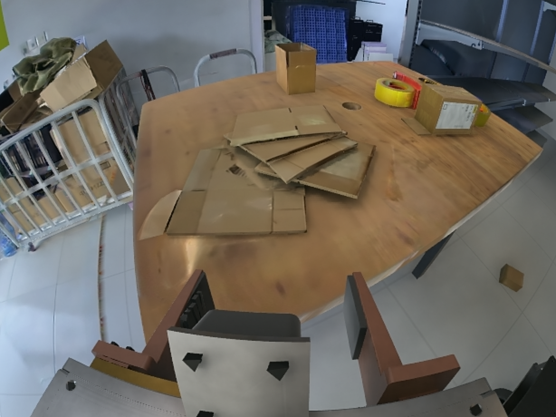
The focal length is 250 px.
Looking down the gripper's axis, the fingertips are behind the flat carton located at 291,172 by 25.7 centimetres.
Right now, point 347,271 is 18.1 centimetres from the gripper tips.
Getting the fingertips onto point 314,144 requires moving 3.9 centimetres right, 2.5 centimetres up and 33.4 centimetres forward.
For alignment with point 338,274, the direction of travel is right.
The remaining forward travel before the fingers are even with point 338,274 is 13.6 centimetres.
